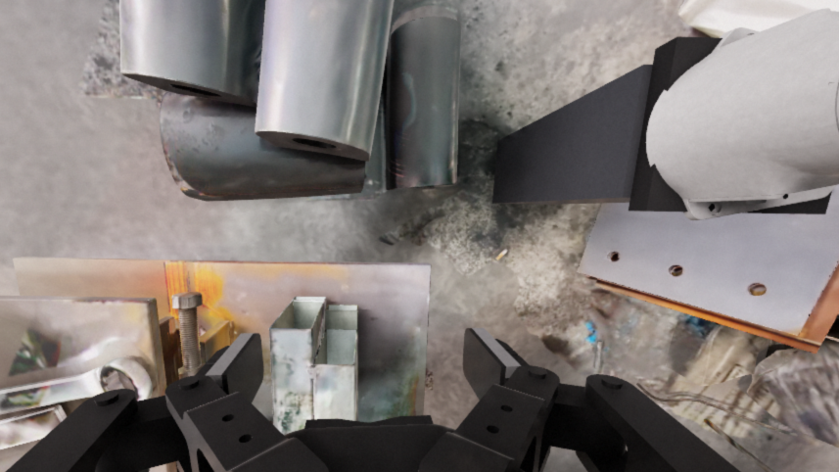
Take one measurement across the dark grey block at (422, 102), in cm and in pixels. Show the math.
True size ≈ 14.6 cm
Opposite edges: (386, 101), (458, 104)
Size in the image = sqrt((458 - 386)^2 + (104 - 101)^2) = 72 px
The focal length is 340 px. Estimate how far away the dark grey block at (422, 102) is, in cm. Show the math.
Distance = focal length * true size / size in the image = 340 * 14.6 / 72 = 68.9 cm
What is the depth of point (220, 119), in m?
0.50
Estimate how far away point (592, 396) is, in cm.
9.4
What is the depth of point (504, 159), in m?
0.74
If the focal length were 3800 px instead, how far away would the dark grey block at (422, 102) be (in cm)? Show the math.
Distance = focal length * true size / size in the image = 3800 * 14.6 / 72 = 770.6 cm
